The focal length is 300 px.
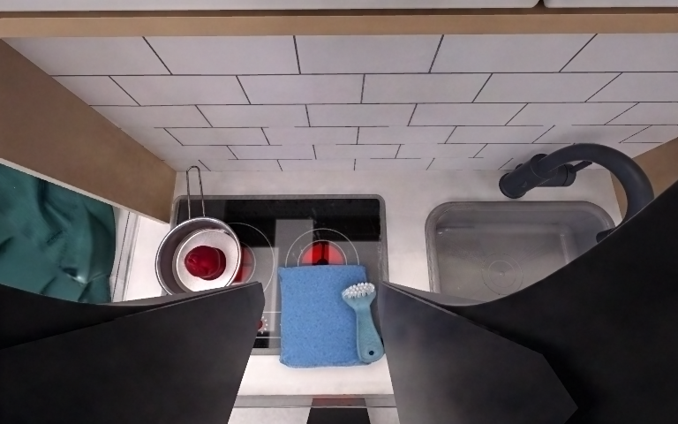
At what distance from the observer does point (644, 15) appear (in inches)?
4.45

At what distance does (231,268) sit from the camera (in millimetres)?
370

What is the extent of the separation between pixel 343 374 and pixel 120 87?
1.174 feet

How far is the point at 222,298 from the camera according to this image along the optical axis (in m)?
0.078

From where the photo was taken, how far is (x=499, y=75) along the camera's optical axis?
23.2 centimetres

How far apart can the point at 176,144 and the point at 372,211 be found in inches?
9.70

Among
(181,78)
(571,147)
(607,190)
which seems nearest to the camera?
(181,78)

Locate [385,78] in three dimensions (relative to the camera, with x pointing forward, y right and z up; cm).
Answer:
(23.4, 3.7, 10.6)

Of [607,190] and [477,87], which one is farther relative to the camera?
[607,190]

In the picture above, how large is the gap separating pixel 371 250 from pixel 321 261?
64 mm

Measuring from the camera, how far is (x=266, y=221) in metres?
0.388

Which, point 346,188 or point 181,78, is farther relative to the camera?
point 346,188

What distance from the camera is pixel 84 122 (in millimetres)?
260

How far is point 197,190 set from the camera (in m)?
0.404

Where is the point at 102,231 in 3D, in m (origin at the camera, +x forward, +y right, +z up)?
(0.890, -0.708, -0.060)

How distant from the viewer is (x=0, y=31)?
4.66 inches

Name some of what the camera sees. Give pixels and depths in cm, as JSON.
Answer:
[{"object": "blue cloth", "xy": [319, 299], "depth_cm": 35.7}, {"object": "tap lever", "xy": [571, 170], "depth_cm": 34.9}, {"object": "silver metal pot", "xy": [164, 264], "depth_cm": 35.3}, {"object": "light blue utensil", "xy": [364, 331], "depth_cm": 34.3}]

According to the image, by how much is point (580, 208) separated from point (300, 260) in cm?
37.2
